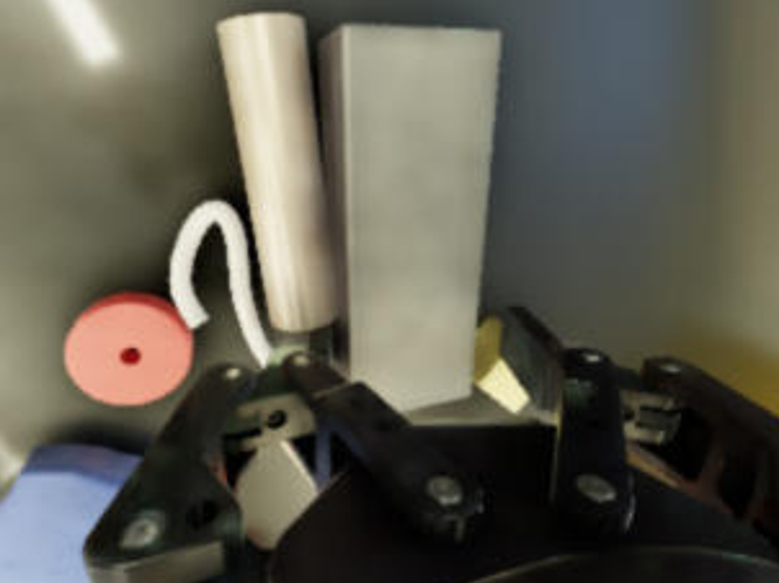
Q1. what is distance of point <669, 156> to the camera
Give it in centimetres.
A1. 19.8 centimetres.

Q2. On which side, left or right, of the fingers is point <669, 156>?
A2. Right.

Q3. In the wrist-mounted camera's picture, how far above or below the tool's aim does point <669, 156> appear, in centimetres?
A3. Up: 6.1 centimetres.

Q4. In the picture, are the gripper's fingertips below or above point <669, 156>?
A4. Below.

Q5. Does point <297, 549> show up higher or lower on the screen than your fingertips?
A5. Lower.

